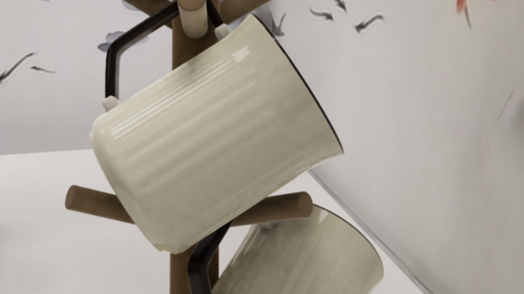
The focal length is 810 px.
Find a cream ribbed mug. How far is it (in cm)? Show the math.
Location: (187, 122)
Edge pixels: (103, 171), (290, 59)
Apparent size = √((290 − 103)² + (171 − 59)²) = 218 px
Real size ≈ 9.8 cm
Distance from the camera = focal length × real size / apparent size = 810 × 9.8 / 218 = 36.4 cm
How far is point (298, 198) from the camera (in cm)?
40.7
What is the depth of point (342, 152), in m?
0.379
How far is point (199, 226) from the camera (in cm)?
37.1
